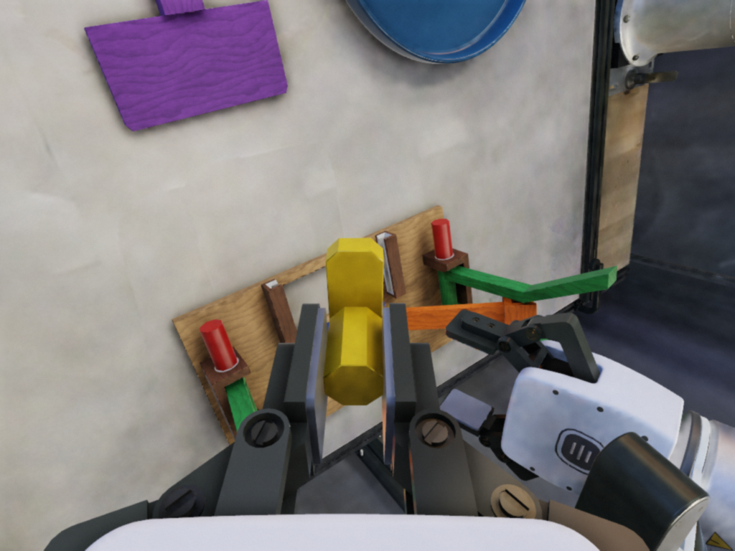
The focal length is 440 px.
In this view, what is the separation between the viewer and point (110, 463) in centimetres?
38.3

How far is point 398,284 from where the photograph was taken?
1.539 feet

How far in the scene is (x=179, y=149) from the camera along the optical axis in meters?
0.341

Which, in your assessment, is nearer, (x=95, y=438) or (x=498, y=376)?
(x=95, y=438)

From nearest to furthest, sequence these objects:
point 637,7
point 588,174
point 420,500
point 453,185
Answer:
point 420,500, point 453,185, point 637,7, point 588,174

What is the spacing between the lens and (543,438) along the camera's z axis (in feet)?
1.029

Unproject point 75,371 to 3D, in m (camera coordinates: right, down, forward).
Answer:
(-0.228, 0.075, 0.347)

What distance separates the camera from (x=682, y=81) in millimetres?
910

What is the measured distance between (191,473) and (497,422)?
1.061 feet

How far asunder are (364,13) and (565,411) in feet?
1.116

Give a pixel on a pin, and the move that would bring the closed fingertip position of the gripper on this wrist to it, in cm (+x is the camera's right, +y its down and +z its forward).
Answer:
(214, 333), offset (-11.9, 2.6, 21.1)

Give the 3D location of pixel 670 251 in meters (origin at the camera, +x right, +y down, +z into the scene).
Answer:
(0.708, -0.056, 1.036)

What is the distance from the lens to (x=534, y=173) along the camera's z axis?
0.579 metres

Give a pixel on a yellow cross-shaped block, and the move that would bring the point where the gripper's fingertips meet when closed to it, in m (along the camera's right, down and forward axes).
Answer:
(359,309), offset (0.002, -0.009, -0.002)

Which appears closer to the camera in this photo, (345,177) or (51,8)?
(51,8)

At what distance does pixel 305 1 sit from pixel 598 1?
0.404 m

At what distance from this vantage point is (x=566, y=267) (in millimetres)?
686

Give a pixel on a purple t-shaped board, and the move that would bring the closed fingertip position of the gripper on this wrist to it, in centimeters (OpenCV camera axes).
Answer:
(189,65), offset (-12.5, -17.2, 17.3)

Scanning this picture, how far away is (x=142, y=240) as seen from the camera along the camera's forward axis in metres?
0.345

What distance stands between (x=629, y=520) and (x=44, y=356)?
38.6 centimetres
